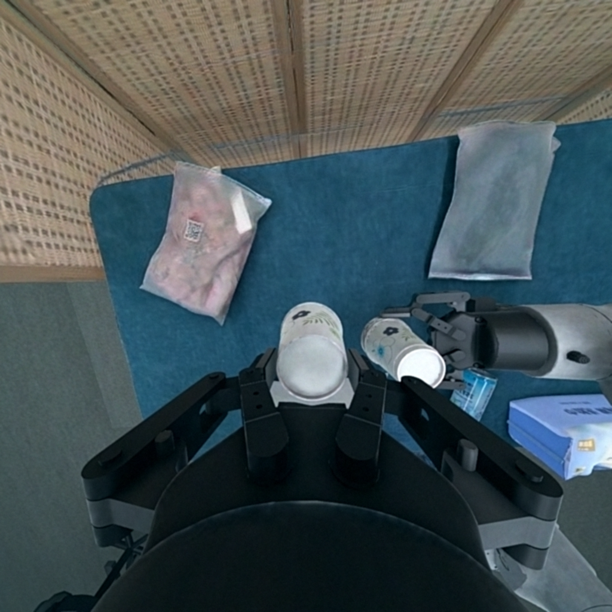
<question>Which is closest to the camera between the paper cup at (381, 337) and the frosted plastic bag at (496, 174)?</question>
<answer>The paper cup.</answer>
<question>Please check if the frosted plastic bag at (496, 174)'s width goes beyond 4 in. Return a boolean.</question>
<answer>True</answer>
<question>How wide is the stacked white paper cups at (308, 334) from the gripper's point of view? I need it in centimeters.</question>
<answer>5.0 cm.</answer>
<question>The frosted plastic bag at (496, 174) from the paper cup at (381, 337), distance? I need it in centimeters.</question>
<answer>35.8 cm.</answer>
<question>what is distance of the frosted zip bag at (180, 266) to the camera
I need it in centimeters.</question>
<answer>34.5 cm.</answer>
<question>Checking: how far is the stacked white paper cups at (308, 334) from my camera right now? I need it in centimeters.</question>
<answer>12.8 cm.</answer>
